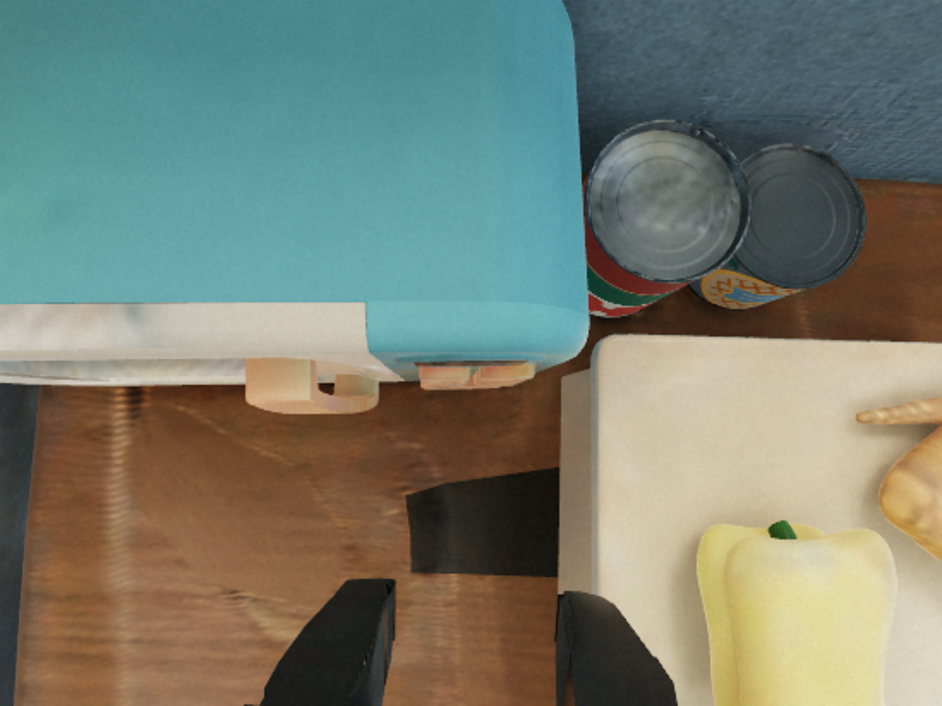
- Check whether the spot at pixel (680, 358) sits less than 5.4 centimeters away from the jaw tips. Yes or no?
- no
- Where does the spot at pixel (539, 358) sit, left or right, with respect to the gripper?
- Pretty sure it's right.
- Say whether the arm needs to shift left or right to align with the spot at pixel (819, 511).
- The answer is right.
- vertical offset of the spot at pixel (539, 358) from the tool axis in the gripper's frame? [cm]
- Go 5.0 centimeters up.
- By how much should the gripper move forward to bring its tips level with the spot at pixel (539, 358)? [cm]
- Around 3.8 centimeters to go.
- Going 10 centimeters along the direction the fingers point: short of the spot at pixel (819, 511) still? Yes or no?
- no
